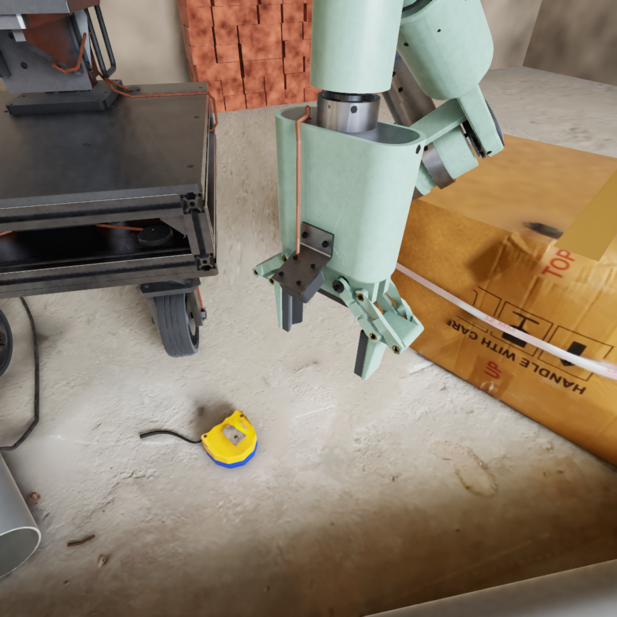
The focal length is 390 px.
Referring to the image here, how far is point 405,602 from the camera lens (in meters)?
0.46

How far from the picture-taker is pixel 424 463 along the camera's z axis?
58.5 centimetres

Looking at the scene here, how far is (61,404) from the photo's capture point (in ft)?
2.19

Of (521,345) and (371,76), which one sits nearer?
(371,76)

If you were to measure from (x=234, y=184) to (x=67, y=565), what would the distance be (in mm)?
1149

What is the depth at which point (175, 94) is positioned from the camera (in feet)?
2.52

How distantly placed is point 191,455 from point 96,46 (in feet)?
2.34

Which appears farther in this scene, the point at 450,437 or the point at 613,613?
the point at 450,437

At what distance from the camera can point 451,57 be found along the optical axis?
0.952 feet

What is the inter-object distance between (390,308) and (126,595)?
18.37 inches

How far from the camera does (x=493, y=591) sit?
392 millimetres

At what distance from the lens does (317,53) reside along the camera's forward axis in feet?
0.68

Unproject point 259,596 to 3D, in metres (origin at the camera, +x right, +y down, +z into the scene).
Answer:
(-0.057, 0.340, 0.461)

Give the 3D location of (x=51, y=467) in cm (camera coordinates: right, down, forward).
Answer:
(-38.3, 23.7, 58.3)

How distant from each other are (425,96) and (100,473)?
0.66 m

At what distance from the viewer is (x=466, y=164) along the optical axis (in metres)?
0.42

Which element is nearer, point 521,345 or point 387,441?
point 521,345
